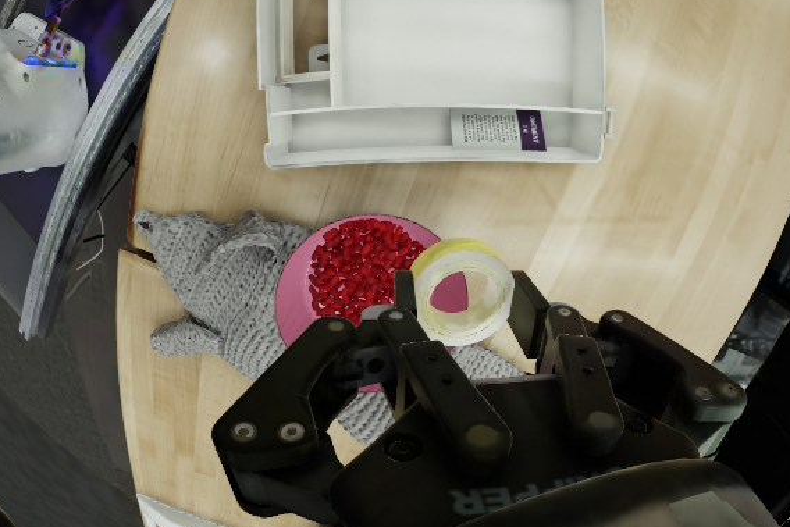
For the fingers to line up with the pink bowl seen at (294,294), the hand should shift 9 cm left.
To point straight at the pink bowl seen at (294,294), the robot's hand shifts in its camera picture down.
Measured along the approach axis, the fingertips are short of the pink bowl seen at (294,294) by 8 cm.
